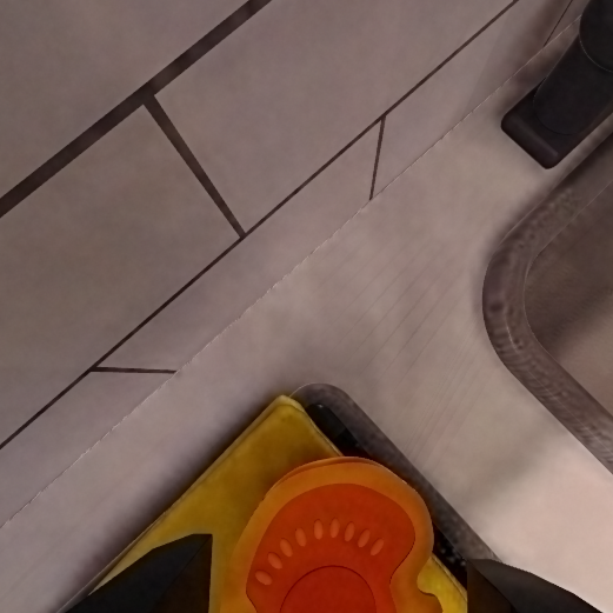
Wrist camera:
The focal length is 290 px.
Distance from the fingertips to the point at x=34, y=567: 0.114 m.
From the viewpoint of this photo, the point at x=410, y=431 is 0.103 m away.
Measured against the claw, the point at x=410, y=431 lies right.
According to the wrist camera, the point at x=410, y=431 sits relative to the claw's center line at 0.026 m up.
